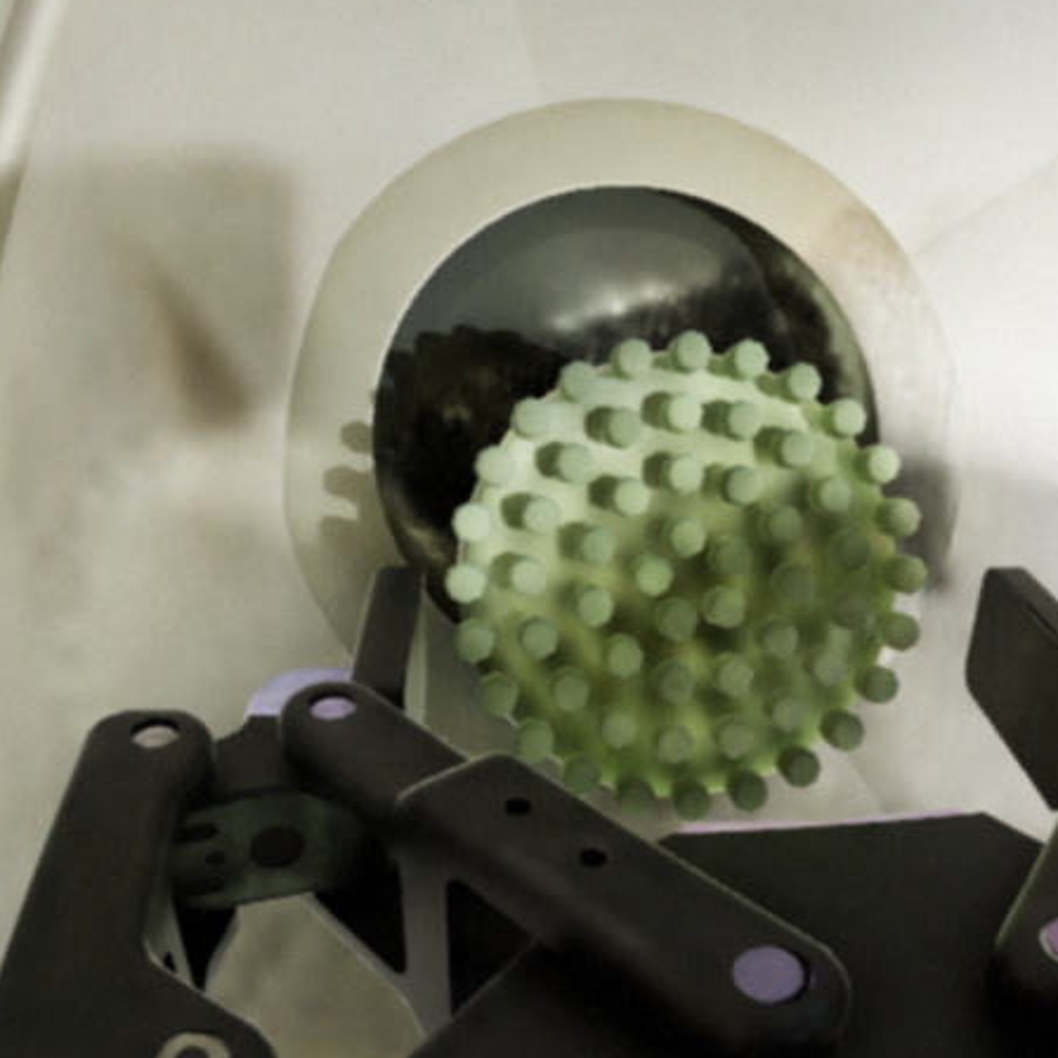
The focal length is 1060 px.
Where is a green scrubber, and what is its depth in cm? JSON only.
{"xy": [624, 546], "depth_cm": 13.9}
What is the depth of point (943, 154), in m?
0.17
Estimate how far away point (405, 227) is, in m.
0.17
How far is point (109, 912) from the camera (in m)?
0.08
